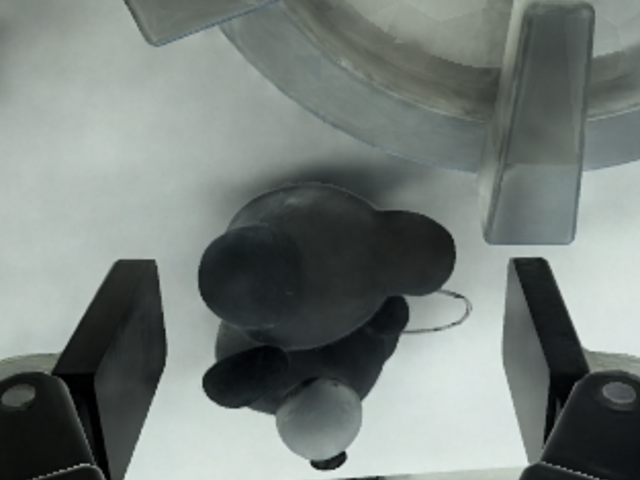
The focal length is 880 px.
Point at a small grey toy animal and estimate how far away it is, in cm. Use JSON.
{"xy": [301, 319], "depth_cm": 16.8}
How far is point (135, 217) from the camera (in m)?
0.195
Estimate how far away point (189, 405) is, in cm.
23.5
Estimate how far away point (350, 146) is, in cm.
18.3
